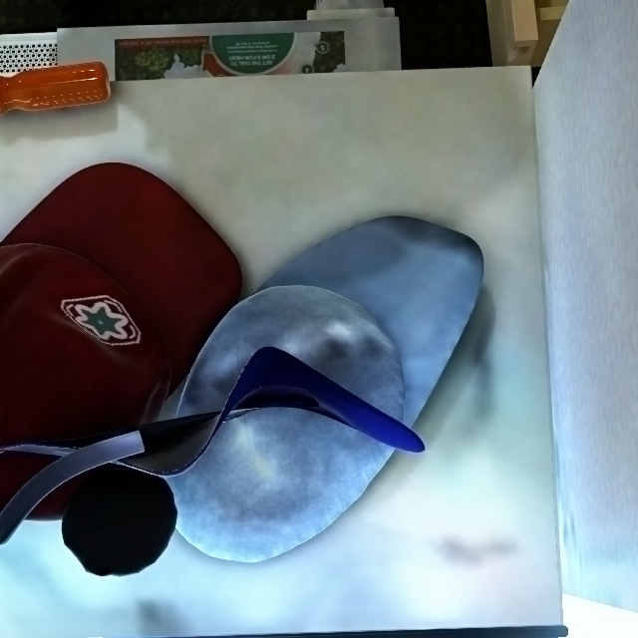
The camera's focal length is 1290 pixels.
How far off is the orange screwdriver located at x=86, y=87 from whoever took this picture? Roughly 93.1 centimeters.
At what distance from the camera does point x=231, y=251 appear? Close to 93.0 centimeters.
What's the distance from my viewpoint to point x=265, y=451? I'd say 86.5 centimeters.
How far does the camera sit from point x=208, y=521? That's 86.7 centimeters.
